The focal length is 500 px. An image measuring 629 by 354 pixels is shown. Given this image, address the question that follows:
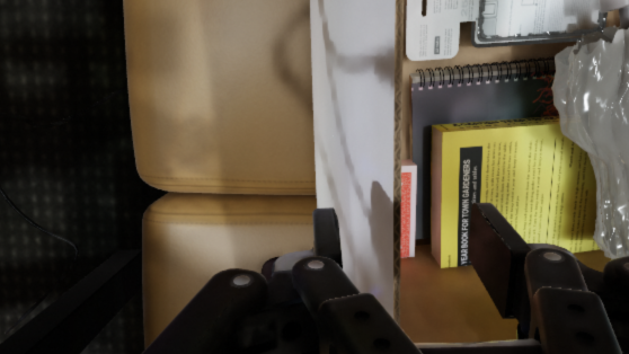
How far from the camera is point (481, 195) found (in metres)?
0.424

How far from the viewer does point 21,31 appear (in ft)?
2.982

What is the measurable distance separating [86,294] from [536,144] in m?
0.676

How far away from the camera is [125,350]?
102.5 cm

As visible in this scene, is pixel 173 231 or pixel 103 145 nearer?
pixel 173 231

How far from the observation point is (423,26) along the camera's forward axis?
39.6 cm

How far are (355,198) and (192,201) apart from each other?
28.0 centimetres

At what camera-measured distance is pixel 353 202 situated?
0.273m

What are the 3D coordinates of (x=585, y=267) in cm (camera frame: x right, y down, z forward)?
(7.1, 2.4, 12.8)

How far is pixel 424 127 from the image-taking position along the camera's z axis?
43.3cm

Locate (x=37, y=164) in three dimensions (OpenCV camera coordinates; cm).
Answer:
(-52.4, -2.5, 95.6)

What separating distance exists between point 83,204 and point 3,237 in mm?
178

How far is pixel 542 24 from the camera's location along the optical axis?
15.97 inches

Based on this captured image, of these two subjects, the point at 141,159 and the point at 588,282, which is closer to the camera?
the point at 588,282

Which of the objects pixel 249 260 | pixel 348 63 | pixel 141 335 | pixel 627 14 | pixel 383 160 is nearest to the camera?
pixel 383 160

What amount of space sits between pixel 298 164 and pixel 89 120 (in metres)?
0.625

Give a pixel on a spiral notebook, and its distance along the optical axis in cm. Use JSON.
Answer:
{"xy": [430, 106], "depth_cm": 42.7}

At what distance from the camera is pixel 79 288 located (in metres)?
0.797
